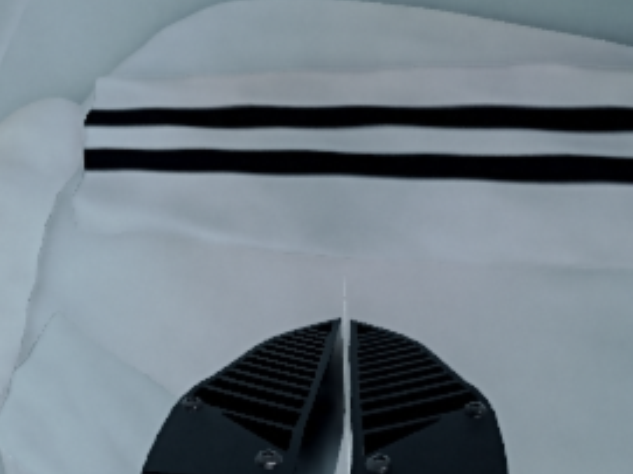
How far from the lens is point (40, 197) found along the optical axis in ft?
0.814

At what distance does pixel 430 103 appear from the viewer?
0.209 m

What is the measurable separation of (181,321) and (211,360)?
0.016 metres

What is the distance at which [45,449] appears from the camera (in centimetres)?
23.5

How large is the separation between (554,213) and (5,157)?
0.215 metres

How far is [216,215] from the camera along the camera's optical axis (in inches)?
8.87

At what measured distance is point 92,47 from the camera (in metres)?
0.287

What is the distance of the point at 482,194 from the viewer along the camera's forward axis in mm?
194

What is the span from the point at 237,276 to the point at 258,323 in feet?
0.056

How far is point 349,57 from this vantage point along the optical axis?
0.227 meters

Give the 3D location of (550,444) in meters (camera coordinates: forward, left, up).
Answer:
(0.180, -0.064, -0.060)

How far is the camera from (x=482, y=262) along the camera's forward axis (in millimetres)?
197

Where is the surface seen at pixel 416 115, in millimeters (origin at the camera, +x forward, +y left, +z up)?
(209, -31, 38)

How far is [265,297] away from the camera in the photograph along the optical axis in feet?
0.709

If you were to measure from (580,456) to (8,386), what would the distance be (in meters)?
0.208

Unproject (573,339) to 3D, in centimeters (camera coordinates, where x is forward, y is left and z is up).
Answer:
(18.6, -7.3, -3.1)

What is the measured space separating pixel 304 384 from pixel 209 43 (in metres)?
0.165
